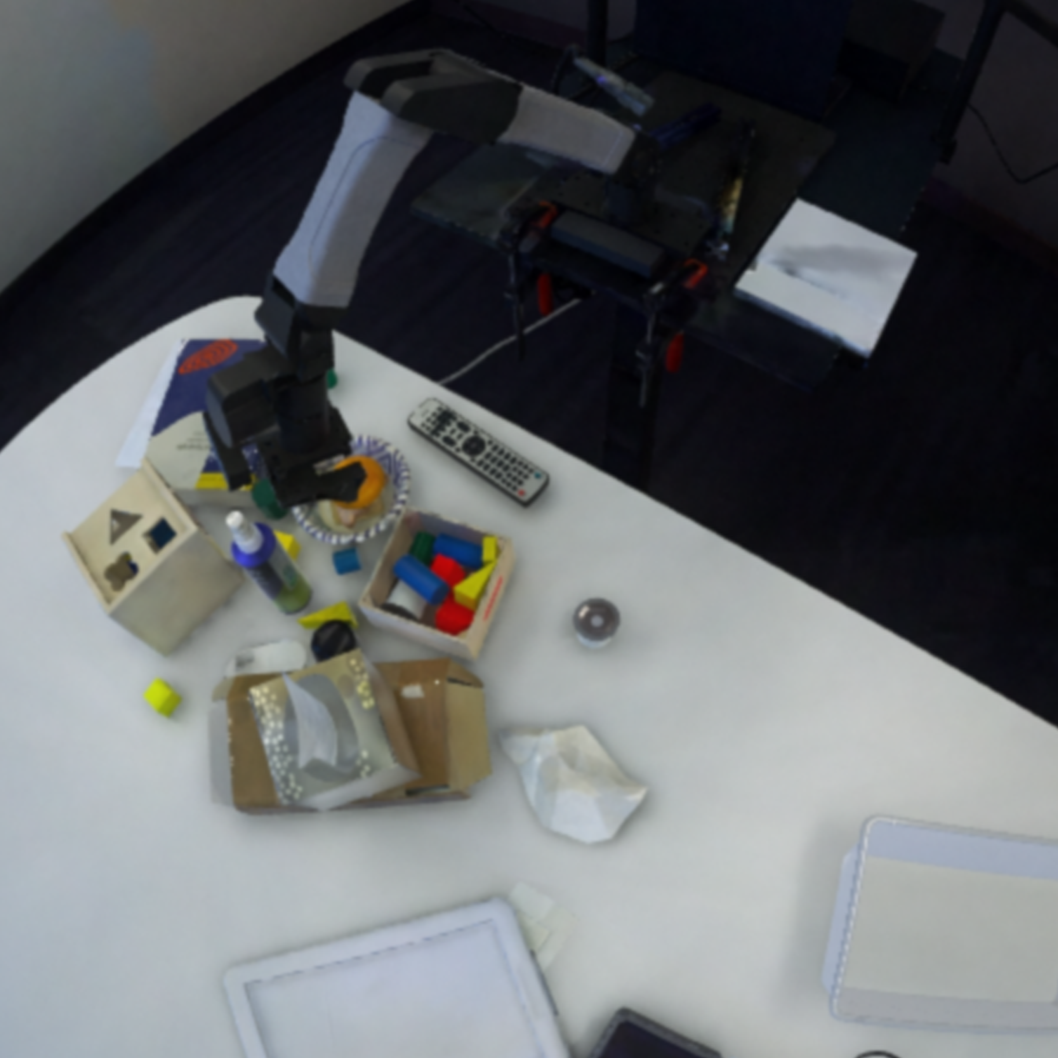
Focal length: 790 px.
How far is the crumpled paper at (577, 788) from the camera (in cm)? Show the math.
Physical size ≈ 15.3 cm
Endpoints: (514, 728), (619, 829)
Size in the image = sqrt((619 - 514)^2 + (829 - 728)^2) = 146 px
Depth = focal length * physical size / size in the image = 790 * 15.3 / 146 = 82.8 cm
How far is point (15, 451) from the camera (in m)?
0.923
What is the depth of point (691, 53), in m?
1.122
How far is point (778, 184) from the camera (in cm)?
101.7
